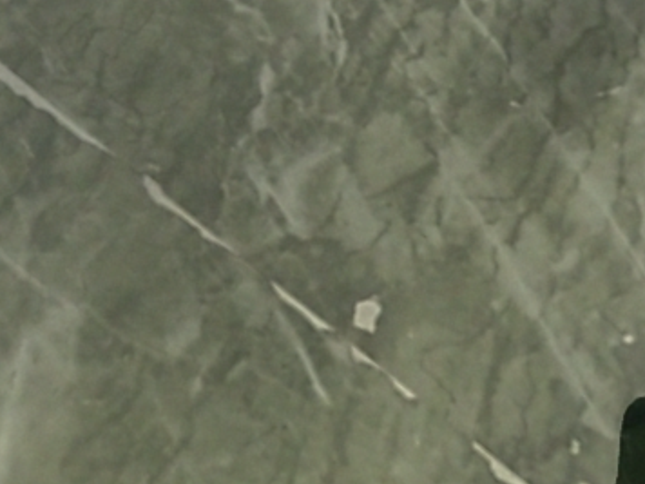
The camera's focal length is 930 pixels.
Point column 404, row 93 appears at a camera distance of 238 mm.
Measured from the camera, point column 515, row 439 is 212 mm away.
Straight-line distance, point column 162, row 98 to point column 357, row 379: 85 mm.
